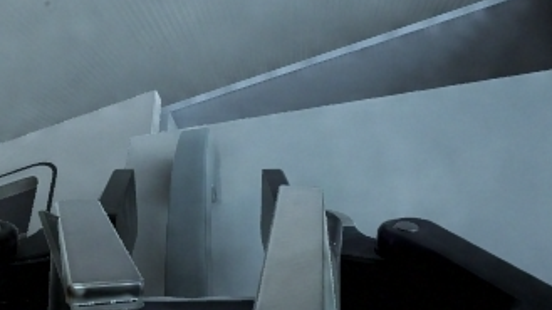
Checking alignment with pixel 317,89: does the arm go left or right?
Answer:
right
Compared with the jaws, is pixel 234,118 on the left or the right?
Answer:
right
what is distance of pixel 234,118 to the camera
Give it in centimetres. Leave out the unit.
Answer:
38.3
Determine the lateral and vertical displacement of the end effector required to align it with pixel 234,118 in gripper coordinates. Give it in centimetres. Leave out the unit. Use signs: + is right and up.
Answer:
(2.2, -2.3)
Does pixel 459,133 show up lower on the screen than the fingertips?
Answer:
no
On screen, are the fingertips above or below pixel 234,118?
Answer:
below
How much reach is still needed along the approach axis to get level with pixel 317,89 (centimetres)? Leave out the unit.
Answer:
19.6
